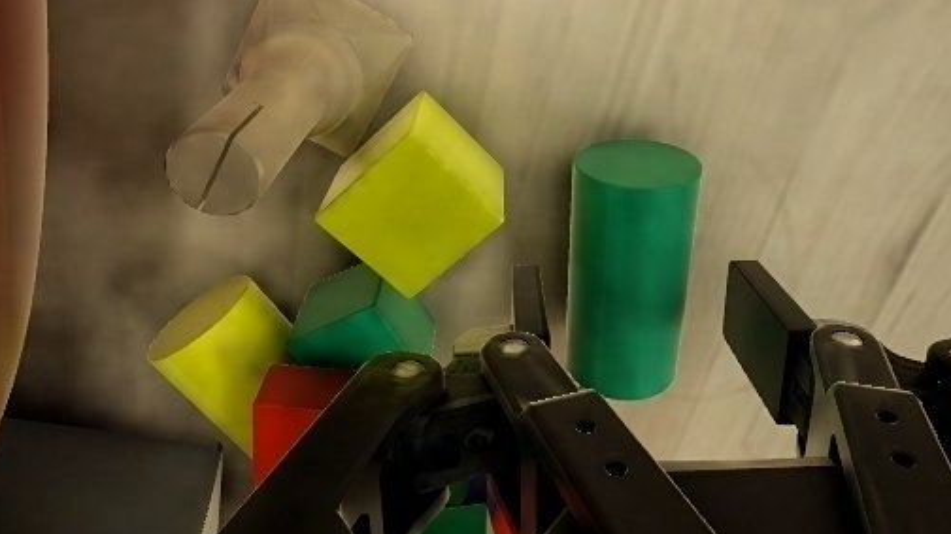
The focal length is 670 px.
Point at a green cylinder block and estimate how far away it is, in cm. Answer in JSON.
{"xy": [633, 253], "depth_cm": 15.0}
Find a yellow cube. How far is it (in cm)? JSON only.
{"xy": [383, 212], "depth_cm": 14.4}
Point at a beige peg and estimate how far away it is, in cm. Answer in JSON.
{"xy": [310, 34], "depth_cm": 13.5}
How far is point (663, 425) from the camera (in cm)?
21.4
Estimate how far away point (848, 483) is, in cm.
8.7
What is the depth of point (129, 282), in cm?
18.2
